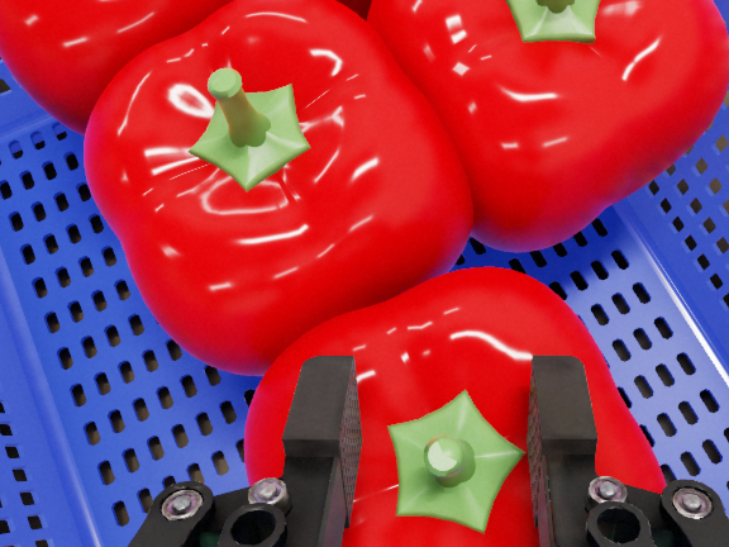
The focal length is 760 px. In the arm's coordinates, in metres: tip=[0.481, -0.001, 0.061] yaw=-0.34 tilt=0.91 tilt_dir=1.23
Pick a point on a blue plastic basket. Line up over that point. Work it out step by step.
Blue plastic basket: pixel (711, 346)
Going straight down, the gripper lands at: (445, 424)
Gap right in the image ≈ 0.077 m
Gap up in the image ≈ 0.035 m
Image right, in the arm's axes = (cos(yaw), sin(yaw)) = (cos(-0.34), sin(-0.34)) = (0.943, -0.333)
Image up, in the arm's axes = (-sin(yaw), cos(yaw)) = (0.333, 0.943)
Move = gap right · image right + gap up · image up = 0.077 · (0.943, -0.333) + 0.035 · (0.333, 0.943) = (0.084, 0.007) m
Target = tip + move = (0.481, -0.001) + (0.084, 0.007) = (0.565, 0.006) m
Distance to move = √(0.084² + 0.007²) = 0.084 m
Already lined up (within 0.02 m)? 0.084 ≥ 0.02, so no
